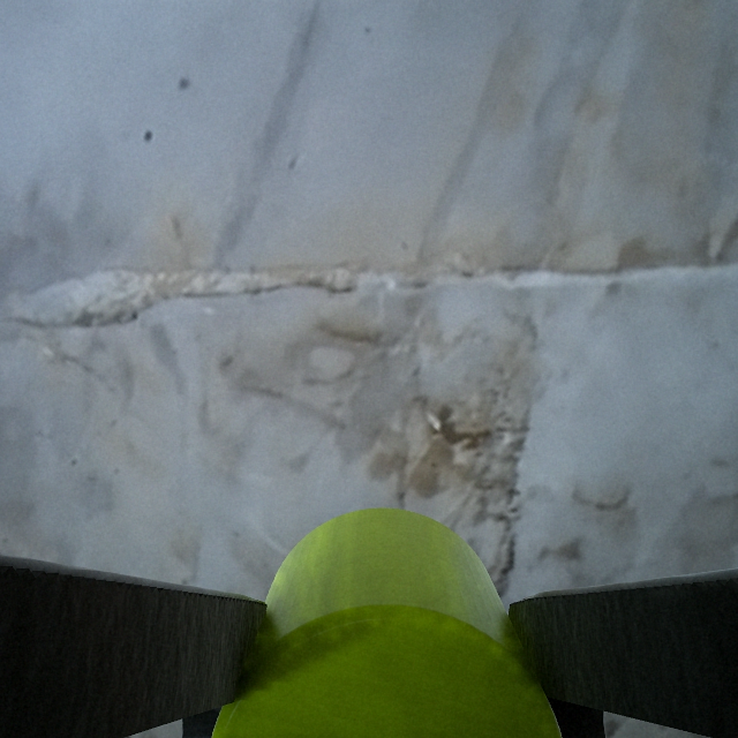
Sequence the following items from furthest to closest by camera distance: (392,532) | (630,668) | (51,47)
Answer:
(51,47)
(392,532)
(630,668)

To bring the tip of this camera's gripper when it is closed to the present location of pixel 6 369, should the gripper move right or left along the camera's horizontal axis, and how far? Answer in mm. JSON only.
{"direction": "left", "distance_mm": 73}

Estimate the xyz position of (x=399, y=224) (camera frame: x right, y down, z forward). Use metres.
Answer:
(0.006, -0.028, 0.159)

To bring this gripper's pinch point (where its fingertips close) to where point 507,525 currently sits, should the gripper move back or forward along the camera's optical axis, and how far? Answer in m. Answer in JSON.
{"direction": "forward", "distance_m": 0.077}

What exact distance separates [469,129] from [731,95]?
0.051 m

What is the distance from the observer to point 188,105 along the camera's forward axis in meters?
0.156

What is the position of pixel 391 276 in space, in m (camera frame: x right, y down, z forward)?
(0.004, -0.018, 0.160)

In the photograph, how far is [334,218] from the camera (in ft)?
0.522

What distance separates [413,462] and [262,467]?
1.19 inches

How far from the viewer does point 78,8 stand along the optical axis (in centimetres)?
15.4

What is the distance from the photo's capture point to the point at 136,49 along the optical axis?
15.5 centimetres

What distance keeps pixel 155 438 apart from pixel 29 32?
8.1 centimetres

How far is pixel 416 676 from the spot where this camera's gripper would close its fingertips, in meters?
0.027

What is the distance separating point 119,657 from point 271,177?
0.130m

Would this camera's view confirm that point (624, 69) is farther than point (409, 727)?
Yes

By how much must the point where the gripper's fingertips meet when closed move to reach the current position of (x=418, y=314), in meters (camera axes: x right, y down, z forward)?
(0.008, -0.042, 0.073)

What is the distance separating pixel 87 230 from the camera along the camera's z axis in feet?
0.520

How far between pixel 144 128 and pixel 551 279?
3.31 inches

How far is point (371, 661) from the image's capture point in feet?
0.205

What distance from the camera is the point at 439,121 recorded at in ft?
0.517

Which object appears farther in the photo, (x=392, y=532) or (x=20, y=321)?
(x=20, y=321)

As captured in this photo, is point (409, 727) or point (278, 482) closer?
point (409, 727)

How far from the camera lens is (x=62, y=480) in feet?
0.535

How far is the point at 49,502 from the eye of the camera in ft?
0.536

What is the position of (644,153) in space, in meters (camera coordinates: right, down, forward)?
(0.053, -0.042, 0.159)

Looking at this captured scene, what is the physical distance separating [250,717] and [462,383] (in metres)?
0.106

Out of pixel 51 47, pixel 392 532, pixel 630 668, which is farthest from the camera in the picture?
pixel 51 47
